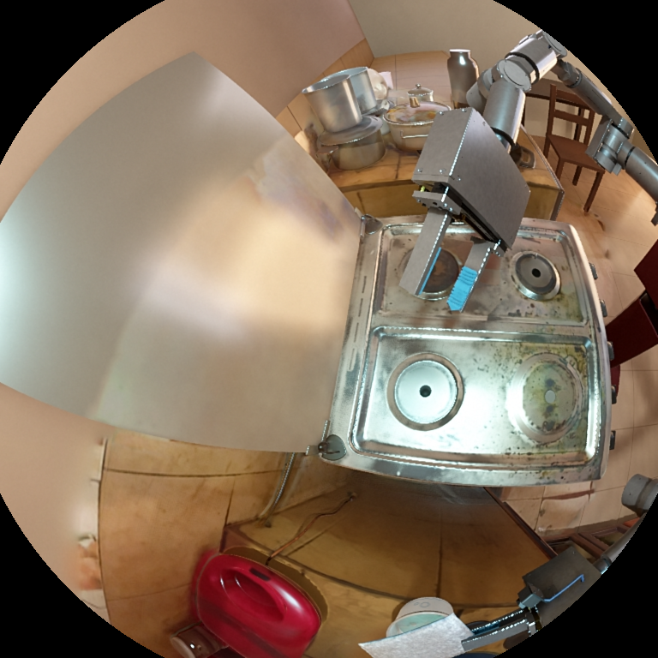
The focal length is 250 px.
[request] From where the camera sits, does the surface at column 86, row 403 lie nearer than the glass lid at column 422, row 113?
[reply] Yes
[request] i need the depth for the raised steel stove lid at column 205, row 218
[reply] Roughly 25.5 cm
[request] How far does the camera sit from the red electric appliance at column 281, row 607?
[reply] Roughly 22.1 cm
